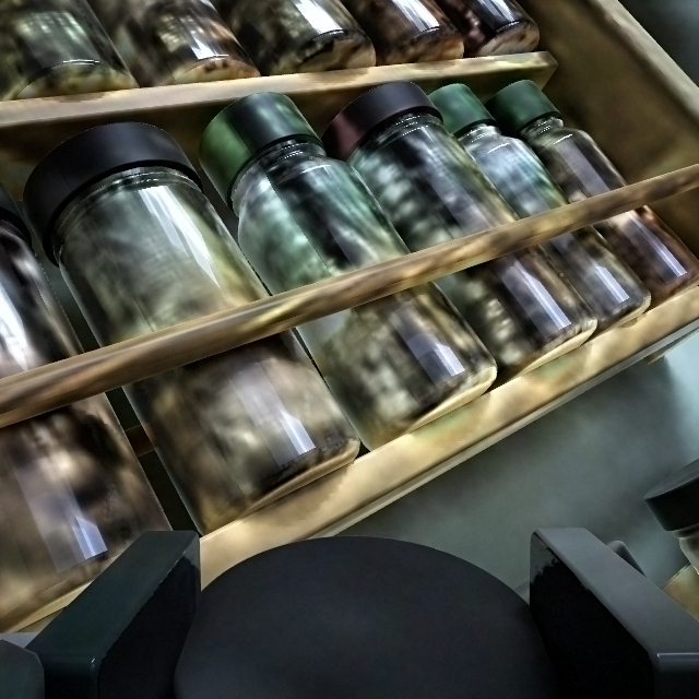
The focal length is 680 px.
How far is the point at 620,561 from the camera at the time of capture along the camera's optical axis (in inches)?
2.98

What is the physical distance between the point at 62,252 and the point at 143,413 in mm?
49

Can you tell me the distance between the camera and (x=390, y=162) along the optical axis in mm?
222

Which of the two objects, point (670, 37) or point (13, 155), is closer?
point (13, 155)

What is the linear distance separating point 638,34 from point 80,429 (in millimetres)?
272

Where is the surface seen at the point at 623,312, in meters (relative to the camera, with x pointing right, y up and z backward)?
(0.093, 0.012, -0.230)

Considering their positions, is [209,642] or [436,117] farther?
[436,117]

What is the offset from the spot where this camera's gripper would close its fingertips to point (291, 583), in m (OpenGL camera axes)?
(-0.010, 0.002, -0.001)

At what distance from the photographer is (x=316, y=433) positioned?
155 millimetres

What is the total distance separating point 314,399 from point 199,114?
0.109 meters

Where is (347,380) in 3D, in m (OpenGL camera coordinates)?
(0.000, -0.009, -0.185)

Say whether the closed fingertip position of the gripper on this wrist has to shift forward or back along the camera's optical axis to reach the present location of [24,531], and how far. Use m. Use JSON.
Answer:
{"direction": "forward", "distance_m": 0.033}

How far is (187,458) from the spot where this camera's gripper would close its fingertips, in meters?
0.074

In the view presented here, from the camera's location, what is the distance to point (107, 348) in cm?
13.9

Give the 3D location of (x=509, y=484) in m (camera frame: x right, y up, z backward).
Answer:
(0.061, -0.051, -0.259)

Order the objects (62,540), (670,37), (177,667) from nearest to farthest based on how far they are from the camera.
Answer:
(177,667), (62,540), (670,37)

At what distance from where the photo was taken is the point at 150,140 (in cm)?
18.2

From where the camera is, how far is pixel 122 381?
5.50 inches

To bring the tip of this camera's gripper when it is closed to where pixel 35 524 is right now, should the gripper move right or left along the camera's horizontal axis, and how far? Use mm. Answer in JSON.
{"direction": "left", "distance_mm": 61}

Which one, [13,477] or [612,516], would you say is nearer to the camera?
[13,477]

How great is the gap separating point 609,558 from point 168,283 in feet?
0.392

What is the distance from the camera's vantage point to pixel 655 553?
267 mm

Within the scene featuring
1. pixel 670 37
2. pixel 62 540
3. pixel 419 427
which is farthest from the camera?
pixel 670 37

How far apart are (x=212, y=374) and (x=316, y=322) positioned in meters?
0.044

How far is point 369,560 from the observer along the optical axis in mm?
100

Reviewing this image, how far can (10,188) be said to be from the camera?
19.8 centimetres
